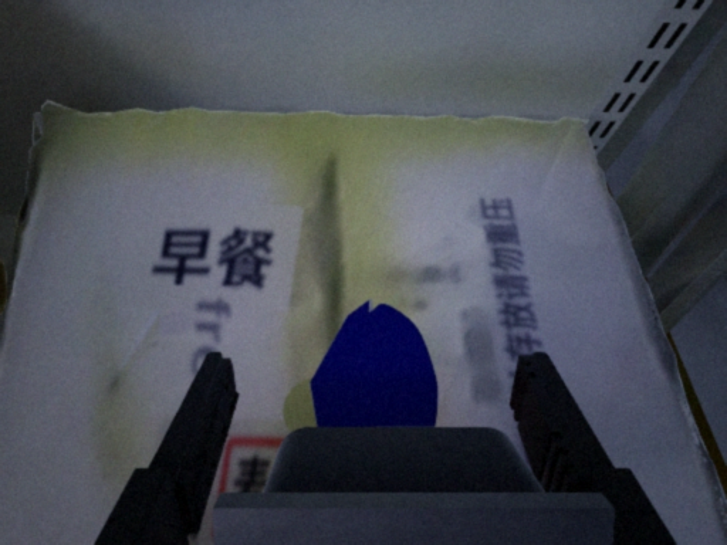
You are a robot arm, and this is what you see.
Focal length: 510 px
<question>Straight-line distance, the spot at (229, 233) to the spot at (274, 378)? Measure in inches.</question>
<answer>2.7</answer>
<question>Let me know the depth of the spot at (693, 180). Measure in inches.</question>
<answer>15.3</answer>
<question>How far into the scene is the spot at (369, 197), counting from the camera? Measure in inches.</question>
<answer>9.4</answer>
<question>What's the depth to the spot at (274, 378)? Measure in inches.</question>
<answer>7.7</answer>
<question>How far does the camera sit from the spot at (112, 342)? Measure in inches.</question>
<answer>7.8</answer>
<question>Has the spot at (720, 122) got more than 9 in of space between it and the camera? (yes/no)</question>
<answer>Yes</answer>
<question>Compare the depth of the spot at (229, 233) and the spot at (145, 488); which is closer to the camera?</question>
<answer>spot at (145, 488)</answer>
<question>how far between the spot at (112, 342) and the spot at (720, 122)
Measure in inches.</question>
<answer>15.4</answer>
